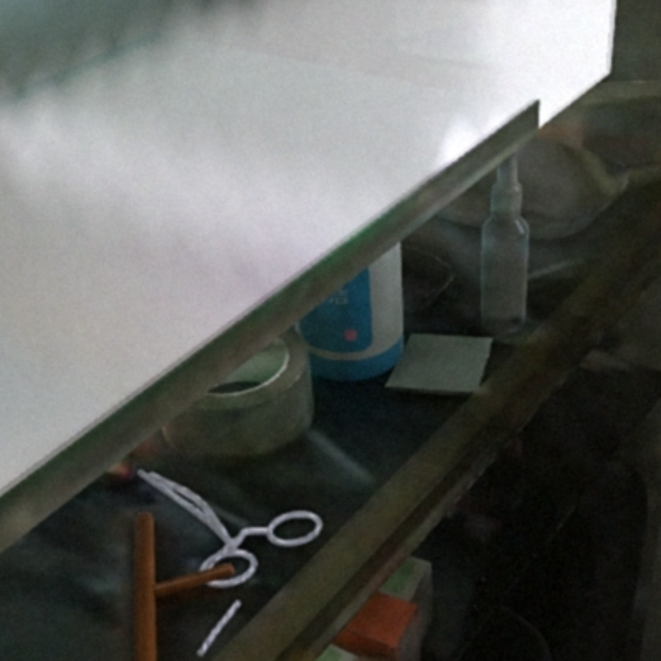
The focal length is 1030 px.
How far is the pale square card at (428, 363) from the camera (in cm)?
71.0
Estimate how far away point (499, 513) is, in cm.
89.1
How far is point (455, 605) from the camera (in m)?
0.816
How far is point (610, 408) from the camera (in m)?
0.997
